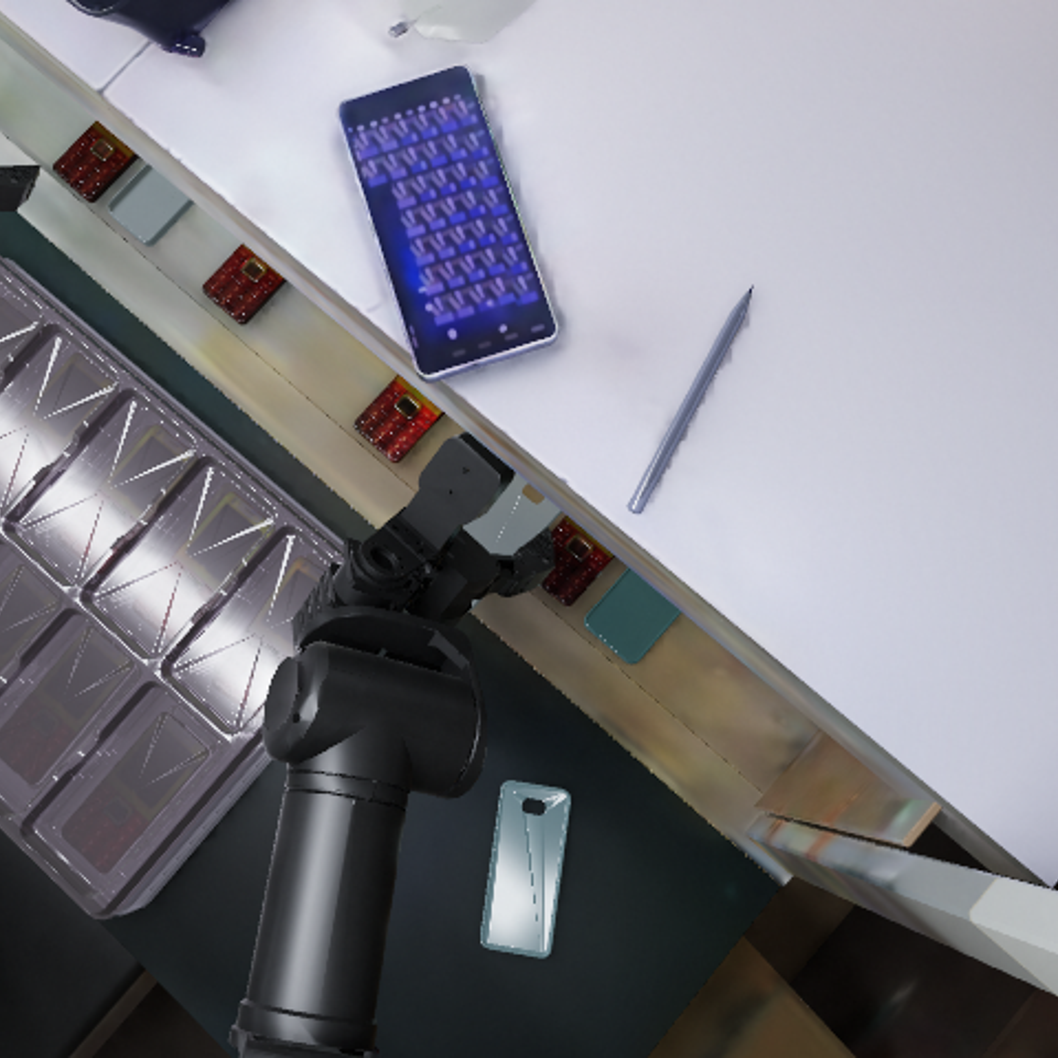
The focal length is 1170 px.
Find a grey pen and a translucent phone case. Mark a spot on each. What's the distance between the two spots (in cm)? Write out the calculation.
Grey pen: pixel (704, 380), depth ≈ 62.2 cm
Translucent phone case: pixel (521, 858), depth ≈ 98.8 cm
Difference in the image plane ≈ 36.3 cm
Depth difference = 98.8 - 62.2 = 36.6 cm
Total distance = sqrt(difference in the image plane^2 + depth difference^2) = sqrt(36.3^2 + 36.6^2) = 51.5 cm
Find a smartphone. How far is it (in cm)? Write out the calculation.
Location: (446, 146)
Edges: (377, 245), (515, 199)
Size in pixels = sqrt((515 - 377)^2 + (245 - 199)^2) = 145 px
True size ≈ 8.0 cm
Depth = focal length * true size / size in pixels = 1170 * 8.0 / 145 = 64.6 cm
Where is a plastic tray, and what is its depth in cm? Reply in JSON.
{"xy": [73, 552], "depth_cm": 100.5}
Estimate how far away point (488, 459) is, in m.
0.77
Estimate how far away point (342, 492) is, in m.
1.06
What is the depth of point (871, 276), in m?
0.63
